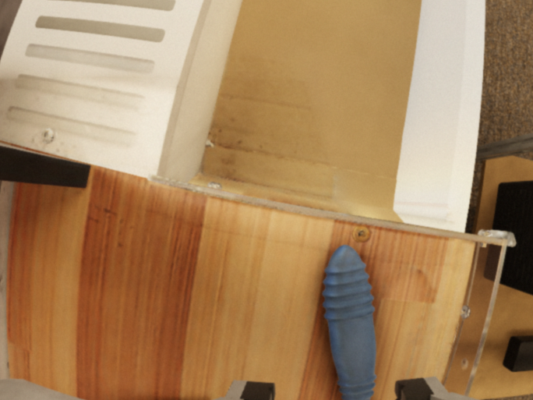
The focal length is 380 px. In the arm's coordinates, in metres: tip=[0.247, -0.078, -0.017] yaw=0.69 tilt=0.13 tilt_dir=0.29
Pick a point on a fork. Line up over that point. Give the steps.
Fork: pixel (358, 391)
Going straight down, the gripper lands at: (318, 347)
Offset right in the image ~ 0.018 m
Offset up in the image ~ -0.019 m
Image right, in the arm's axes = (cos(yaw), sin(yaw)) = (cos(0.69), sin(0.69)) = (0.771, 0.637)
Image up, in the arm's axes = (-sin(yaw), cos(yaw)) = (-0.637, 0.771)
Move = offset right * image right + offset up * image up = 0.018 * (0.771, 0.637) + (-0.019) * (-0.637, 0.771) = (0.026, -0.003) m
Goal = tip + move = (0.247, -0.078) + (0.026, -0.003) = (0.273, -0.081) m
Distance to move = sqrt(0.026**2 + (-0.003)**2) = 0.026 m
Already lined up (within 0.02 m)? 0.026 >= 0.02, so no
